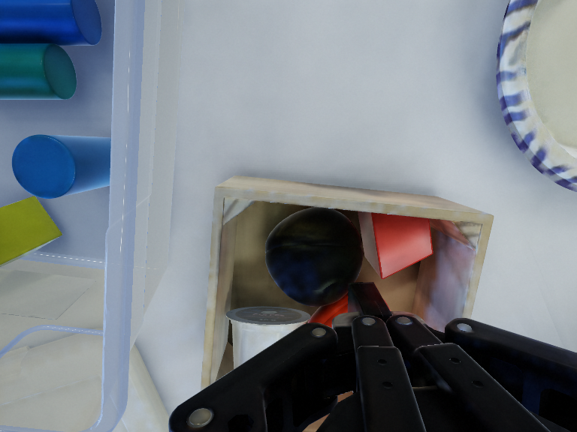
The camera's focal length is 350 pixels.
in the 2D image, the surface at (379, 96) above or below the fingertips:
above
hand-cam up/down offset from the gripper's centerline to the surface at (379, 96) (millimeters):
103 up
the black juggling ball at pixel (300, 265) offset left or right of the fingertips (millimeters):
29 left
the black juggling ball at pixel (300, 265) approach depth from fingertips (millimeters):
11
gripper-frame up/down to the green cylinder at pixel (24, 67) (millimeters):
112 up
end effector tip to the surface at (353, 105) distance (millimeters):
117
